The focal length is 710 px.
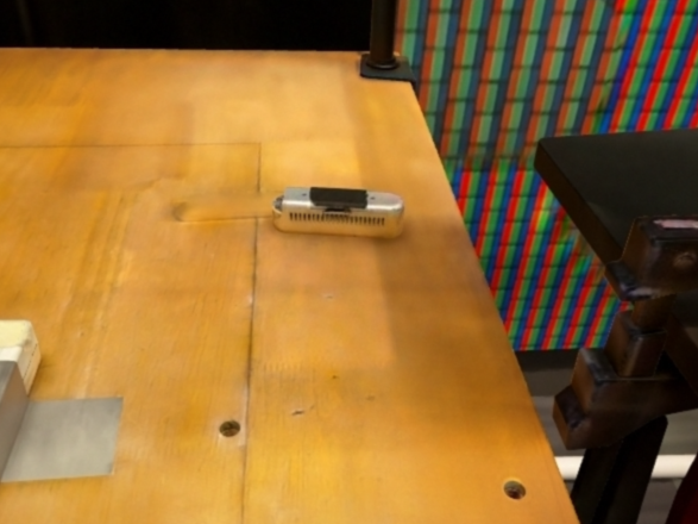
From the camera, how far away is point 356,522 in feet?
0.98

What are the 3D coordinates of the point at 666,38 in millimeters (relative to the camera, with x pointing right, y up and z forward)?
(414, 291, 936)

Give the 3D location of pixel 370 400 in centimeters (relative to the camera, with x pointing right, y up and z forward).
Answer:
(1.1, -6.9, 35.5)

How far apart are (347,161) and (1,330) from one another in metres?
0.29

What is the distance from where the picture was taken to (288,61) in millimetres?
731

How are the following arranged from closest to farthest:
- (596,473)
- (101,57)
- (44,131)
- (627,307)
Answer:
(596,473), (44,131), (101,57), (627,307)

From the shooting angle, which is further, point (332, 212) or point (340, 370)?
point (332, 212)

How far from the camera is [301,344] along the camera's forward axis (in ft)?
1.26

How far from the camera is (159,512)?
0.980 feet

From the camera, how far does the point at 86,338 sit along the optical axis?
0.38 metres

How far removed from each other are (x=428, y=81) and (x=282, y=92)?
1.076 ft

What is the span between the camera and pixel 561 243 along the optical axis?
3.722 feet

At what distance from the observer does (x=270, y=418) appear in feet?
1.12

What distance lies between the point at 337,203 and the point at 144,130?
0.22m

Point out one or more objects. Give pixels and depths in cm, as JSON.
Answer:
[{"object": "white power strip", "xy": [1, 348], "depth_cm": 33.5}]

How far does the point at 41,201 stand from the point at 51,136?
0.10 metres

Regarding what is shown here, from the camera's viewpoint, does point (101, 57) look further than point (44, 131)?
Yes

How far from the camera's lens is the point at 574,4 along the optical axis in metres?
0.89
